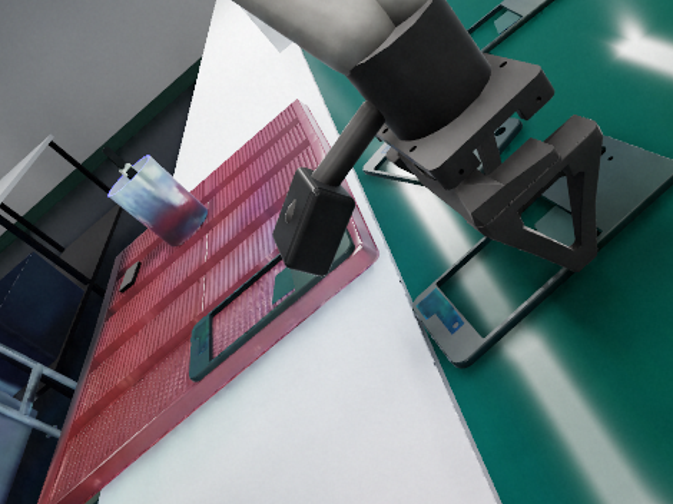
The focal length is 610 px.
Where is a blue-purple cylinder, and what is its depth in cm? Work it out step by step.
Pixel: (178, 205)
Edges: (141, 223), (178, 182)
Apparent size = sqrt((178 - 141)**2 + (223 - 182)**2) = 55 px
Physical size ~ 6.1 cm
Depth = focal length * physical size / apparent size = 610 * 6.1 / 55 = 67.7 cm
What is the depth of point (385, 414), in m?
0.34
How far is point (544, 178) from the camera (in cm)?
25.7
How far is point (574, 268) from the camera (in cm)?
30.8
